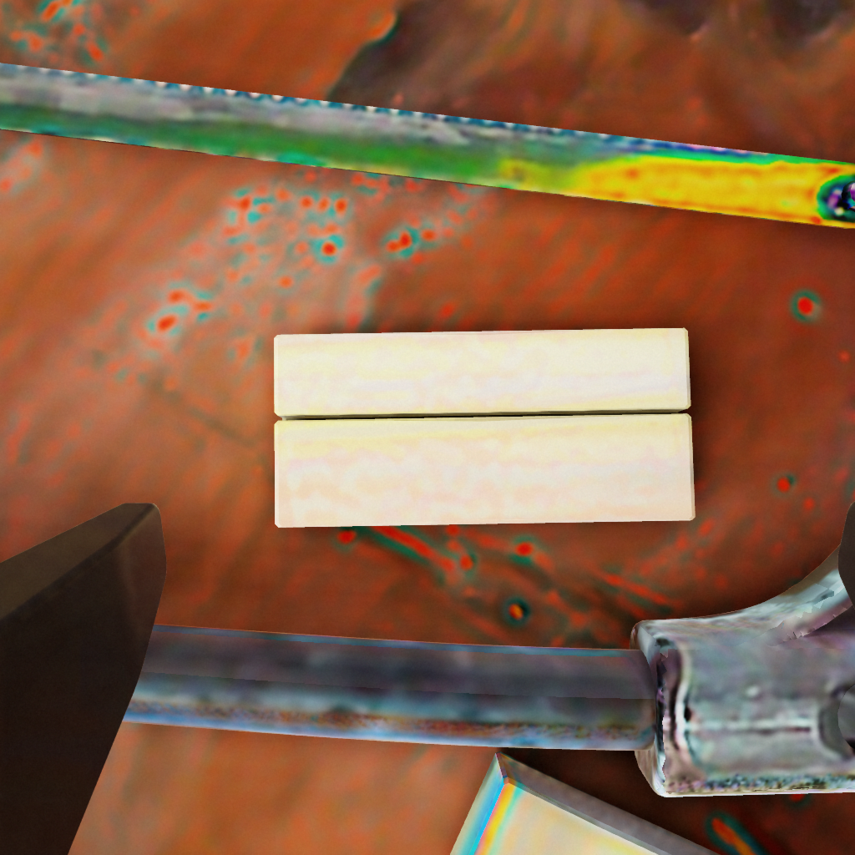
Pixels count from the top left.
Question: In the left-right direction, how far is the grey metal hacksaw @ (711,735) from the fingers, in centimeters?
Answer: 3.6 centimeters to the right

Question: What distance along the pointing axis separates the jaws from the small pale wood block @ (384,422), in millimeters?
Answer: 45 millimeters

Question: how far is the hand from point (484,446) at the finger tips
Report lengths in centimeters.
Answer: 4.3 centimeters

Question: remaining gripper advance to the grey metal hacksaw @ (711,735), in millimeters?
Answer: 13 millimeters

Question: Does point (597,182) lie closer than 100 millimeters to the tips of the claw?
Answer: Yes

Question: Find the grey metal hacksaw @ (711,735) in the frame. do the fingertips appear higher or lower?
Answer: Higher

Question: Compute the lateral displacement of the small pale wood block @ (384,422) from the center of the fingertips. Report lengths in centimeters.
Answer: 1.7 centimeters to the left

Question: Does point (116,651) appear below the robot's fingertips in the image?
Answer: Yes

